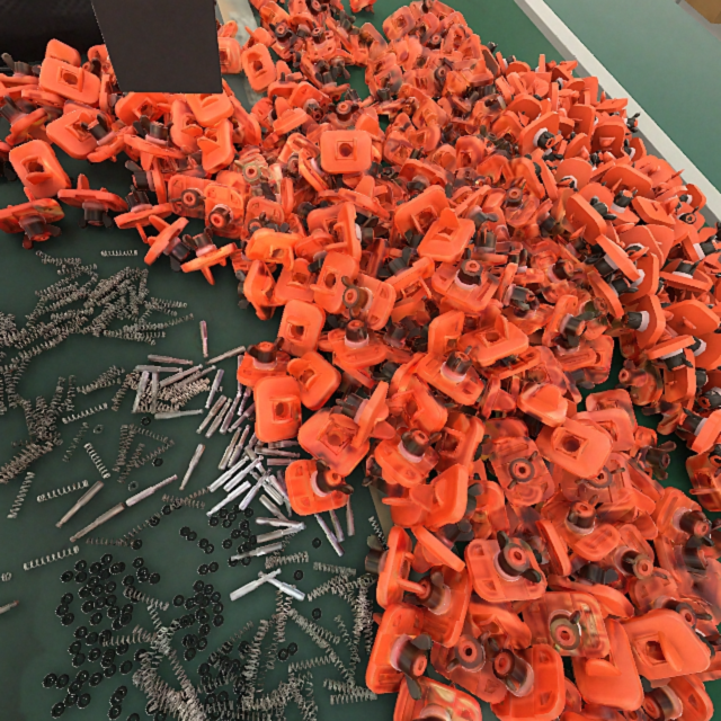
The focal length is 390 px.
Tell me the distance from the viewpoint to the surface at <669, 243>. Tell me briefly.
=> 301 mm from the camera.
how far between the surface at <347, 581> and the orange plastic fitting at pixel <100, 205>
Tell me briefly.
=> 280 mm or so.
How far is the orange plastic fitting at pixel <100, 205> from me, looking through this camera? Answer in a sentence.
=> It's roughly 264 mm from the lens.
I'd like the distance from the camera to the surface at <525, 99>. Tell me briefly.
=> Roughly 328 mm.
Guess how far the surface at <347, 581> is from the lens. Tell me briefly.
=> Around 200 mm.
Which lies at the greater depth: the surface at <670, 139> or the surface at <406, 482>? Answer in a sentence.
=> My answer is the surface at <670, 139>.
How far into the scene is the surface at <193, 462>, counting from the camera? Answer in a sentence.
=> The camera is 213 mm from the surface at <193, 462>.
